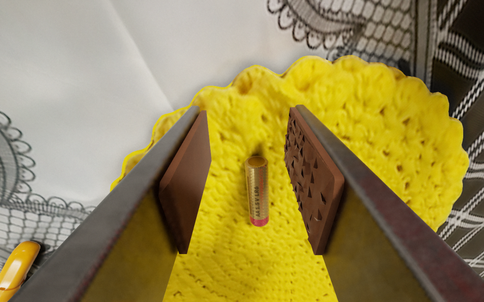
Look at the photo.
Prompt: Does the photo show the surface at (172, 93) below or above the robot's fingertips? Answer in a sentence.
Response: In the photo, the surface at (172, 93) is above the robot's fingertips.

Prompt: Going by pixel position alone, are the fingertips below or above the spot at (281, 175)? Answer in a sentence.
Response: In the camera image, the fingertips are above the spot at (281, 175).

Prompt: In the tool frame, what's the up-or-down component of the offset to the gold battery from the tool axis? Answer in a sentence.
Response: Moving 0.061 m down aligns it.

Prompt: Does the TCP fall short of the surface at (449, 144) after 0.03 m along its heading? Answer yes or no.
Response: Yes

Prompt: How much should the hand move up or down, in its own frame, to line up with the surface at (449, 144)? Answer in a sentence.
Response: Shift 0.029 m down.

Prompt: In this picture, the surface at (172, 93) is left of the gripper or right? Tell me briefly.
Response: Left, judging by the image.

